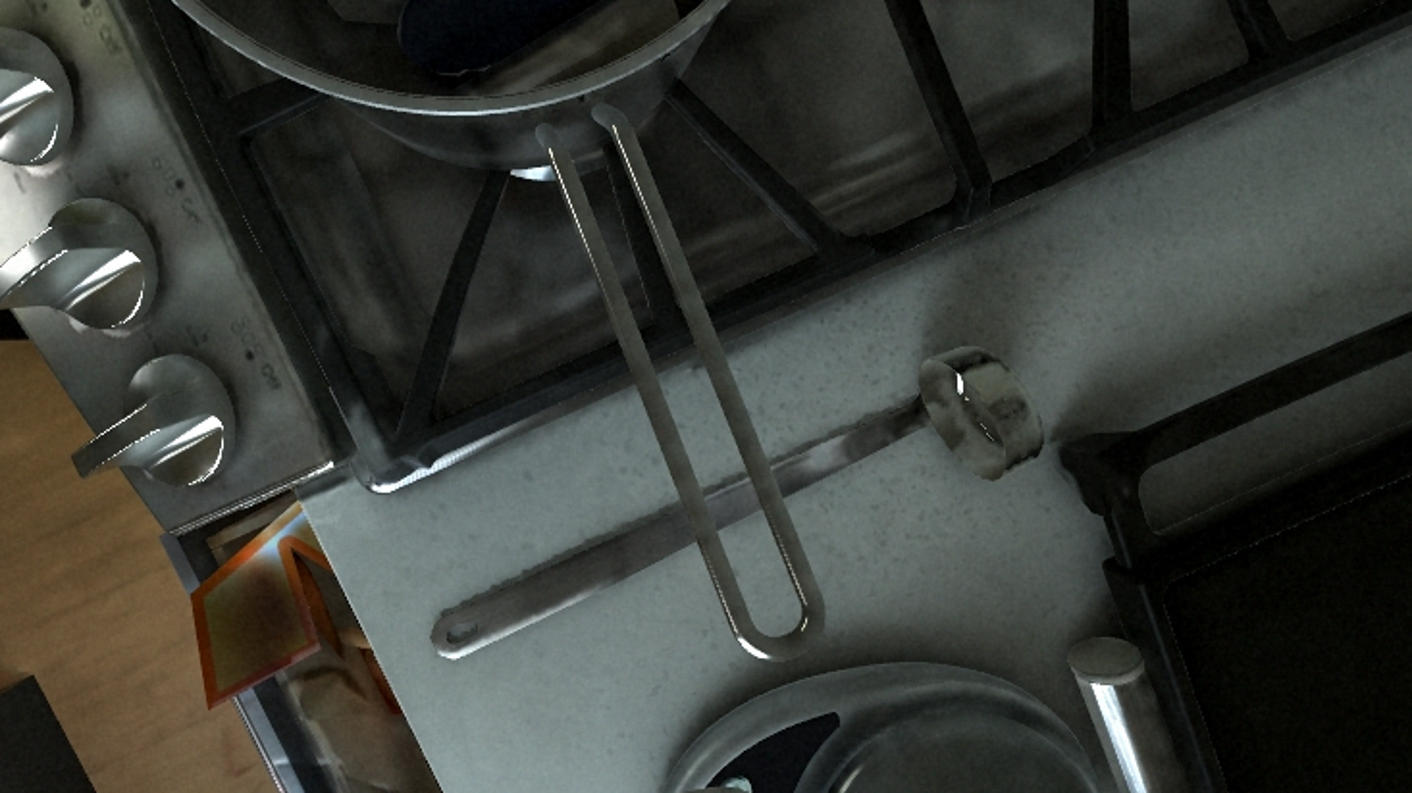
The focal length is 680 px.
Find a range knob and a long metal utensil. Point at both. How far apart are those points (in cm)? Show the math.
Range knob: pixel (91, 281), depth ≈ 26.6 cm
Long metal utensil: pixel (1000, 414), depth ≈ 25.4 cm
Gap across the image ≈ 35.3 cm
Depth gap = 26.6 − 25.4 = 1.2 cm
Distance = √(gap across the image² + depth gap²) = √(35.3² + 1.2²) = 35.3 cm
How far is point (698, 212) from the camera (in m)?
0.328
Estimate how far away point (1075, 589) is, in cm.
32.1
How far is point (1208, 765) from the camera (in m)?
0.294
